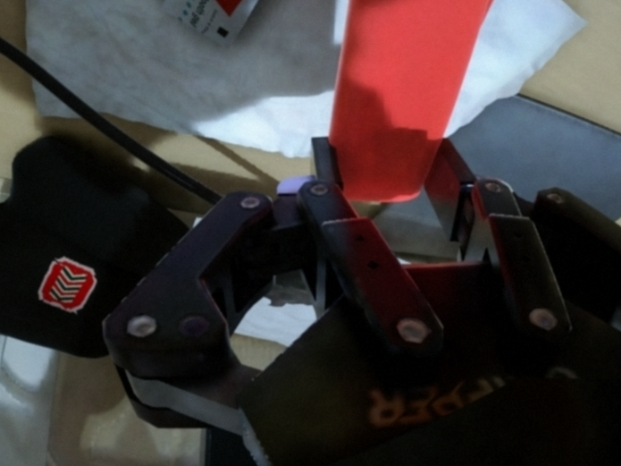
- In this picture, how far from the camera is the black cable at column 162, row 165?
- Around 19.7cm.
- Tell me the distance between the camera and the point at column 423, row 183.
- Approximately 17.1cm.
- For this photo, is the point at column 306, row 440 or the point at column 94, row 176 closer to the camera?
- The point at column 306, row 440, I think.
